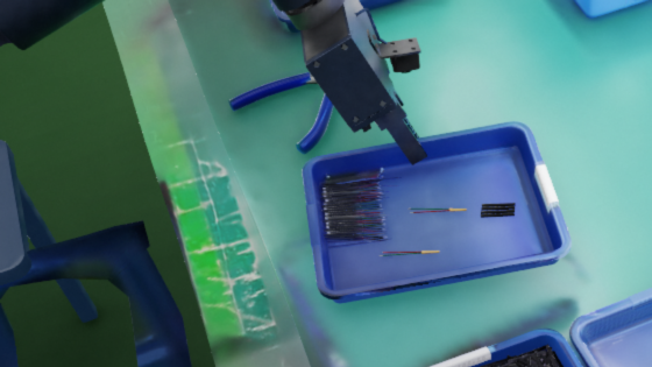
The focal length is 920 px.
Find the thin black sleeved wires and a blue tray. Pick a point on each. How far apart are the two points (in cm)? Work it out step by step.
Thin black sleeved wires: at (346, 233), depth: about 82.9 cm
Blue tray: at (517, 175), depth: about 85.6 cm
Offset in the image plane: about 16.7 cm
Depth offset = 85.6 - 82.9 = 2.7 cm
Total distance = sqrt(offset in the image plane^2 + depth offset^2) = sqrt(16.7^2 + 2.7^2) = 16.9 cm
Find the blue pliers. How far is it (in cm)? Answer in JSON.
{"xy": [249, 97], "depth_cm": 96.0}
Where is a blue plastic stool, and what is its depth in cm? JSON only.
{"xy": [164, 327], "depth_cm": 149.4}
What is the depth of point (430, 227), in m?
0.829
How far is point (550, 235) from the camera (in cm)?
80.5
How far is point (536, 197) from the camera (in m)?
0.835
